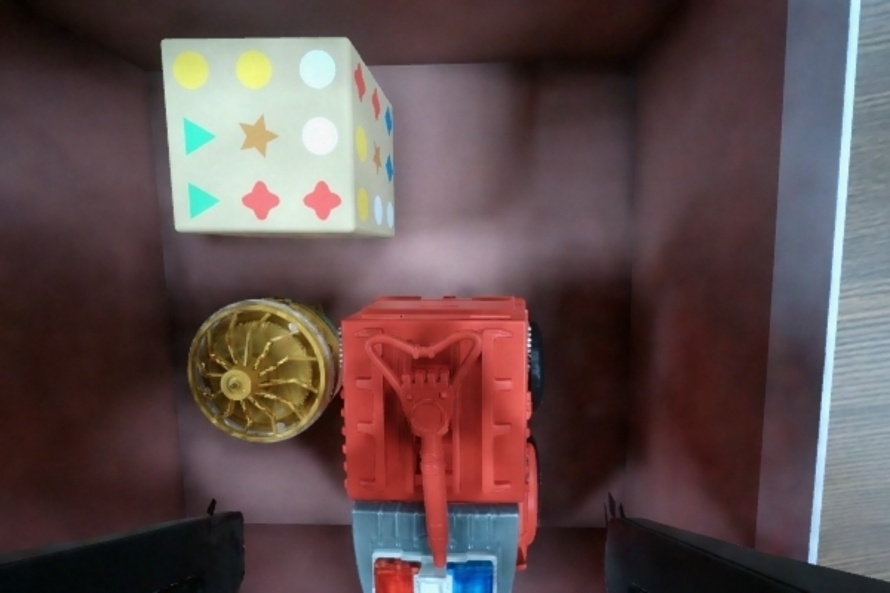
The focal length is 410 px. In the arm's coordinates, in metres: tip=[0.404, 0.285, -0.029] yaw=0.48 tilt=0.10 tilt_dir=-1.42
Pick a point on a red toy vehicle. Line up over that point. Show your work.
Red toy vehicle: at (469, 451)
Going straight down, the gripper lands at: (430, 519)
Gap right in the image ≈ 0.008 m
Gap up in the image ≈ 0.011 m
Image right, in the arm's axes = (cos(yaw), sin(yaw)) = (cos(0.48), sin(0.48)) = (0.887, 0.462)
Image up, in the arm's axes = (-sin(yaw), cos(yaw)) = (-0.462, 0.887)
Move = gap right × image right + gap up × image up = 0.008 × (0.887, 0.462) + 0.011 × (-0.462, 0.887) = (0.002, 0.013) m
New position = tip + move = (0.404, 0.285) + (0.002, 0.013) = (0.406, 0.298) m
Length of the move = √(0.002² + 0.013²) = 0.013 m
Lined up already (within 0.02 m)? 0.013 < 0.02, so yes
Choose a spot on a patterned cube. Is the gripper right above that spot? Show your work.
Patterned cube: at (300, 165)
Going straight down, the gripper lands at: (430, 519)
Gap right in the image ≈ -0.037 m
Gap up in the image ≈ 0.081 m
Image right, in the arm's axes = (cos(yaw), sin(yaw)) = (cos(0.48), sin(0.48)) = (0.887, 0.462)
Image up, in the arm's axes = (-sin(yaw), cos(yaw)) = (-0.462, 0.887)
Move = gap right × image right + gap up × image up = -0.037 × (0.887, 0.462) + 0.081 × (-0.462, 0.887) = (-0.070, 0.055) m
New position = tip + move = (0.404, 0.285) + (-0.070, 0.055) = (0.334, 0.340) m
Length of the move = √((-0.070)² + 0.055²) = 0.089 m
Lined up (within 0.02 m)? 0.089 ≥ 0.02, so no
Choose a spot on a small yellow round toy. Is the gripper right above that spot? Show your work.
Small yellow round toy: at (258, 389)
Going straight down, the gripper lands at: (430, 519)
Gap right in the image ≈ -0.061 m
Gap up in the image ≈ 0.014 m
Image right, in the arm's axes = (cos(yaw), sin(yaw)) = (cos(0.48), sin(0.48)) = (0.887, 0.462)
Image up, in the arm's axes = (-sin(yaw), cos(yaw)) = (-0.462, 0.887)
Move = gap right × image right + gap up × image up = -0.061 × (0.887, 0.462) + 0.014 × (-0.462, 0.887) = (-0.061, -0.016) m
New position = tip + move = (0.404, 0.285) + (-0.061, -0.016) = (0.343, 0.269) m
Length of the move = √((-0.061)² + (-0.016)²) = 0.063 m
Lined up (within 0.02 m)? 0.063 ≥ 0.02, so no
